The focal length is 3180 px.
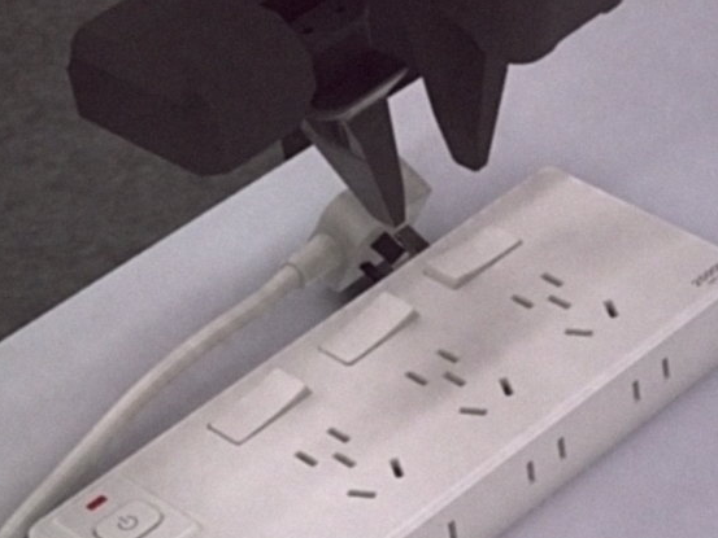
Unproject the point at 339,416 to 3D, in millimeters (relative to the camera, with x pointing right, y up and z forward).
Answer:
(-6, -42, 897)

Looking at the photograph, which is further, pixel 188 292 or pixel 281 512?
pixel 188 292

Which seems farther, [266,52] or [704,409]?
[704,409]

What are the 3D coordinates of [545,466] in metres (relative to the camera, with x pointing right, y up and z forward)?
(0.052, -0.055, 0.890)

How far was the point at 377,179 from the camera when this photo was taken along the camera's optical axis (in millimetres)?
894

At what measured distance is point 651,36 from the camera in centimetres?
107.1

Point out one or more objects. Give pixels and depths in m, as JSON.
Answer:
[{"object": "power plug", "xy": [331, 256], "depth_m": 0.959}, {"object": "white power strip", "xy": [357, 494], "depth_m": 0.872}]

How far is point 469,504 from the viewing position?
872 mm

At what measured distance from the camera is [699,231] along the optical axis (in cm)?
98.3

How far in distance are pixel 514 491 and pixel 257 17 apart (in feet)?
0.512

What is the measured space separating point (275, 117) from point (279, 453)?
0.110 m

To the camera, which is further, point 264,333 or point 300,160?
point 300,160

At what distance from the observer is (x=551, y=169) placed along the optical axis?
0.976 m

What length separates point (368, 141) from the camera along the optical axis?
0.881 metres

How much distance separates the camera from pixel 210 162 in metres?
0.820

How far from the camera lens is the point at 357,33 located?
0.851 meters

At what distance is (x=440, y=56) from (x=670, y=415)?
123 millimetres

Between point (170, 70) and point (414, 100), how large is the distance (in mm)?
253
